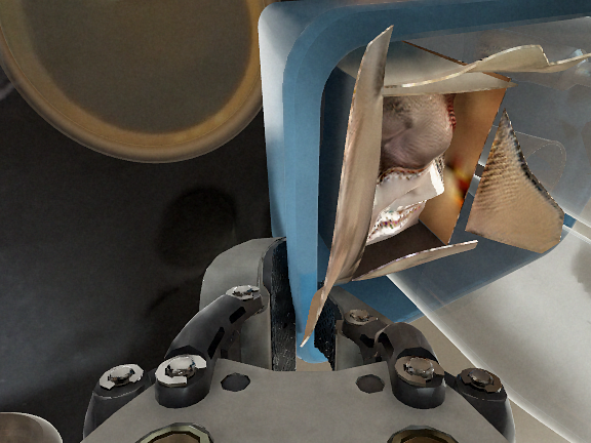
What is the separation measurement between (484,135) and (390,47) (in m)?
0.04

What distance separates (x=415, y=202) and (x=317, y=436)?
83mm

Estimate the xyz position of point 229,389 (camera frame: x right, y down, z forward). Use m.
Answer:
(-0.012, 0.032, 0.075)

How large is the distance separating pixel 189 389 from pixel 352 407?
0.095 feet

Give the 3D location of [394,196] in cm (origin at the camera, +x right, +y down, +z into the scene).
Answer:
(2.8, -0.7, 11.3)

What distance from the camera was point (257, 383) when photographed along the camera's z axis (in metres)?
0.08

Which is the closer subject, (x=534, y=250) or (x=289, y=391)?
(x=289, y=391)

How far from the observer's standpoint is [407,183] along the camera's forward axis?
113 mm

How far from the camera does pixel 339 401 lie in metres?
0.07

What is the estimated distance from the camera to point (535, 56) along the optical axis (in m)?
0.08

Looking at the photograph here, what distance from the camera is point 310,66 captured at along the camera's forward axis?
3.53 inches

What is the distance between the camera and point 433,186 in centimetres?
12.2

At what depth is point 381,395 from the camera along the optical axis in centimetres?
7.3

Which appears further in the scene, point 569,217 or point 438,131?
point 569,217

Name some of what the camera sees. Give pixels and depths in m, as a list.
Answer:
- cardboard box (390, 112): 0.102 m

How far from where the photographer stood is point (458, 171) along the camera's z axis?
12.0 centimetres

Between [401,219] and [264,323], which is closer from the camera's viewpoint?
[264,323]
